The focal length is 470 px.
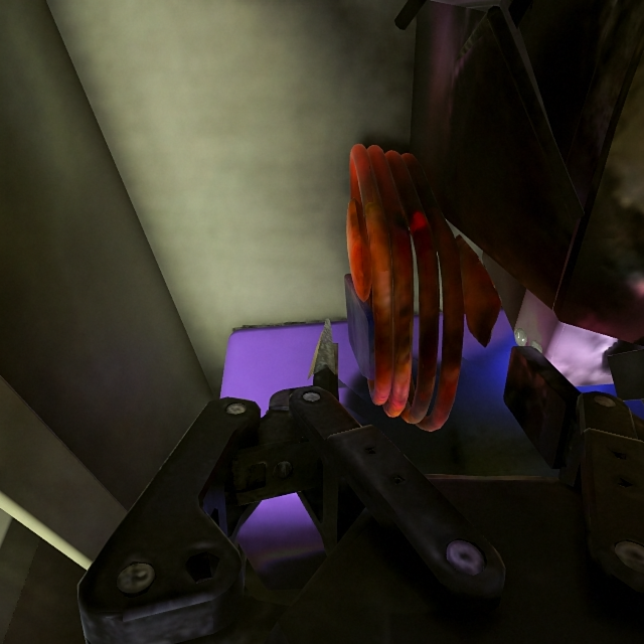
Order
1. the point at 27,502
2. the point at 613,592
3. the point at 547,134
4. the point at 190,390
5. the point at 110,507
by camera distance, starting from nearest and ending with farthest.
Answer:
1. the point at 613,592
2. the point at 547,134
3. the point at 27,502
4. the point at 110,507
5. the point at 190,390

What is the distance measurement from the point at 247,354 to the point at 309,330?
45 millimetres

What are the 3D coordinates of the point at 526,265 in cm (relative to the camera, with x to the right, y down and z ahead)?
(6.8, -1.9, 15.6)

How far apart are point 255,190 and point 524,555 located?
8.84 inches

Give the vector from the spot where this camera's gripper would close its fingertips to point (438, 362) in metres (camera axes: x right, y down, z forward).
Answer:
(0.038, 0.012, 0.125)

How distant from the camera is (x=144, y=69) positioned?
21.5 centimetres

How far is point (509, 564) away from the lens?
0.252 ft

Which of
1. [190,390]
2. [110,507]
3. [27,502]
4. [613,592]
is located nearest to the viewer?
[613,592]

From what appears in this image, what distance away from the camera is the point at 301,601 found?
0.232ft

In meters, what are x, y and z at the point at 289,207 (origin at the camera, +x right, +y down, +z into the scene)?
(-0.019, -0.065, 0.269)

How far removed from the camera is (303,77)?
8.65 inches

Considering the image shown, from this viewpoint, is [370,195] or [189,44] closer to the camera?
[370,195]

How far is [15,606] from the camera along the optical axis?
173mm

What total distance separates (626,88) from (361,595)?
0.133 m

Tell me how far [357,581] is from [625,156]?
12.9 cm

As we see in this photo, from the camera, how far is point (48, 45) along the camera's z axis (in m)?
0.194

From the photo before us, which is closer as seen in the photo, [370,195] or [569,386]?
[569,386]

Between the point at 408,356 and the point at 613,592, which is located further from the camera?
the point at 408,356

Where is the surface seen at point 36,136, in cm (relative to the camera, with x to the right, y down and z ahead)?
(-10.9, -7.1, 18.1)

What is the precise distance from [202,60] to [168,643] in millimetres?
221

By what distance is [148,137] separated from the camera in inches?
9.34

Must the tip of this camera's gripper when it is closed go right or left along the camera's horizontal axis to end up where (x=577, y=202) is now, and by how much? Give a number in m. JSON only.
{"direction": "right", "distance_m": 0.033}

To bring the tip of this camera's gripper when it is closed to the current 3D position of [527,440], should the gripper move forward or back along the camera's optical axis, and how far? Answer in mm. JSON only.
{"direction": "forward", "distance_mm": 84}

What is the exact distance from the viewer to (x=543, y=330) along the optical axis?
20.7cm

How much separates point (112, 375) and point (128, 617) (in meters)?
0.176

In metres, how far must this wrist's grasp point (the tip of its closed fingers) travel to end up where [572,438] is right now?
0.058

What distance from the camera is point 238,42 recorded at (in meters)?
0.208
